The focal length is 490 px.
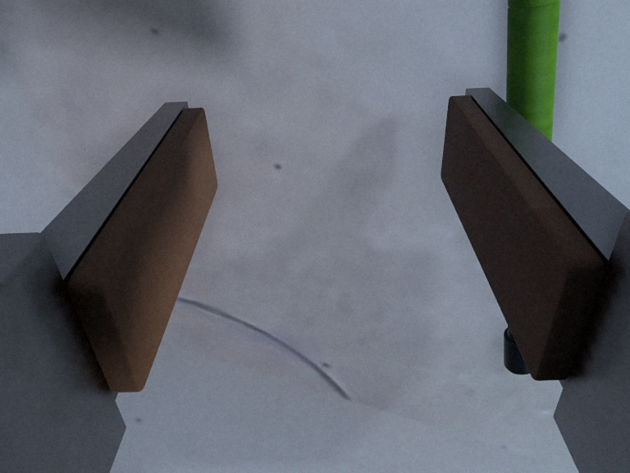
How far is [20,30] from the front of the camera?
107mm

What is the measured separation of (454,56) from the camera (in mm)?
107

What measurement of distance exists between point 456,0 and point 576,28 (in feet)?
0.09

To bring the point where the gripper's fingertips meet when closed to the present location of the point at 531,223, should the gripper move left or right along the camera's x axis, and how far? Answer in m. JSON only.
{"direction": "right", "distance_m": 0.019}

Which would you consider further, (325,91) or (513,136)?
(325,91)

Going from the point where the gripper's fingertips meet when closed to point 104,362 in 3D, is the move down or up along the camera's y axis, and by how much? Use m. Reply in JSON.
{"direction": "down", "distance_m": 0.029}

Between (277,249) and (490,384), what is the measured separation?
8.5cm

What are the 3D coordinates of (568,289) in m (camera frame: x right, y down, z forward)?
(0.022, 0.005, 0.042)

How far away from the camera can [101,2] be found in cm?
10.3

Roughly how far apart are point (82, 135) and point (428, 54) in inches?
3.31

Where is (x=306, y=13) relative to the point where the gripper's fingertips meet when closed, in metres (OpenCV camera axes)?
(-0.004, -0.031, 0.019)

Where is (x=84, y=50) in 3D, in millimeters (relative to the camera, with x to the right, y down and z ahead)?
(-52, -42, 108)

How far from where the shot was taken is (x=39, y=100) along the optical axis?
0.376 ft

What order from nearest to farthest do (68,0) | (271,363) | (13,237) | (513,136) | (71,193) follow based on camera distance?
(13,237) → (513,136) → (68,0) → (71,193) → (271,363)

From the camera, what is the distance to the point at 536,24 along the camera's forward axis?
94 millimetres

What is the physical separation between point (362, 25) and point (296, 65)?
17 mm

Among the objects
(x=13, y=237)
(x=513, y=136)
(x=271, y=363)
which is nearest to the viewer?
(x=13, y=237)

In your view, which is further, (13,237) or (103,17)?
(103,17)

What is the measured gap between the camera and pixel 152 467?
0.609ft

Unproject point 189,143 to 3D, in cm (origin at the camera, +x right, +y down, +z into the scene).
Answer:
(-1.8, -1.4, 7.1)

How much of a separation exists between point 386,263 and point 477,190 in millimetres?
71

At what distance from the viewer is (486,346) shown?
15.0cm

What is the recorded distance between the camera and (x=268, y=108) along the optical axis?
0.11 meters

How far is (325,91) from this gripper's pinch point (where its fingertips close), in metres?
0.03

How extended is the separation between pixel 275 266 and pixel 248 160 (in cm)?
3.2

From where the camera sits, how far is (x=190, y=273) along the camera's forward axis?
13.9 centimetres
